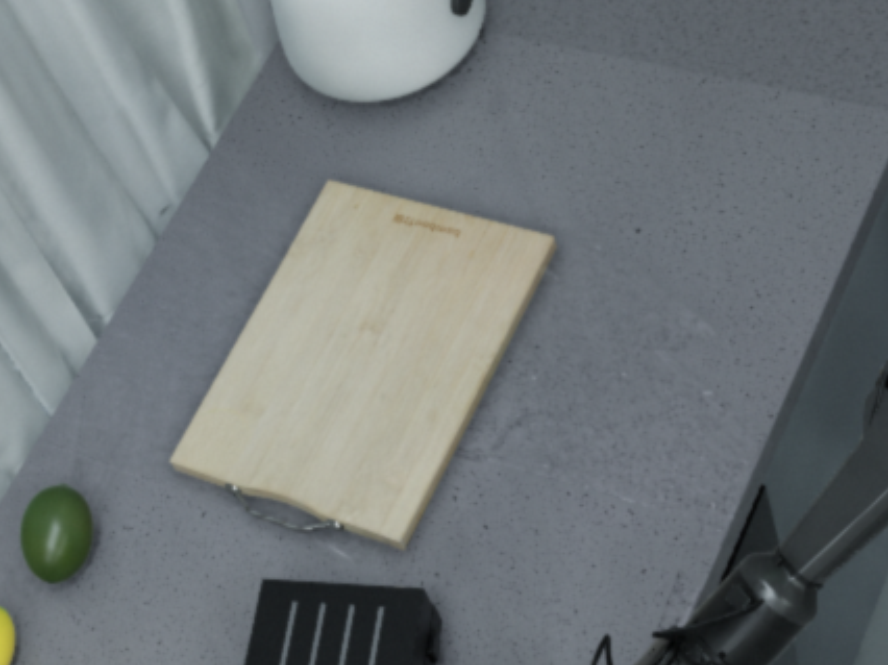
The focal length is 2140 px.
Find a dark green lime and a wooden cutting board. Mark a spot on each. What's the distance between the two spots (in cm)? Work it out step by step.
Dark green lime: pixel (48, 538), depth ≈ 184.1 cm
Wooden cutting board: pixel (376, 276), depth ≈ 194.3 cm
Offset in the image plane ≈ 36.7 cm
Depth offset = 194.3 − 184.1 = 10.2 cm
Total distance = √(offset in the image plane² + depth offset²) = √(36.7² + 10.2²) = 38.1 cm
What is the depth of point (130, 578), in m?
1.859
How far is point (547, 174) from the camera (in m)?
1.969
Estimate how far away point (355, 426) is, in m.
1.854
